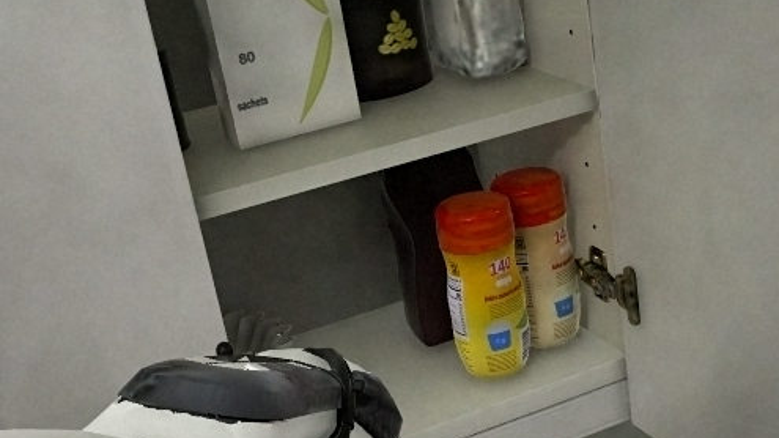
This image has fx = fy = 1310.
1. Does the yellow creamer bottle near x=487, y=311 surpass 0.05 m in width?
yes
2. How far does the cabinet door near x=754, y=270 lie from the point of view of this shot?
Its depth is about 1.044 m.
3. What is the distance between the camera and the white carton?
About 1.151 m.
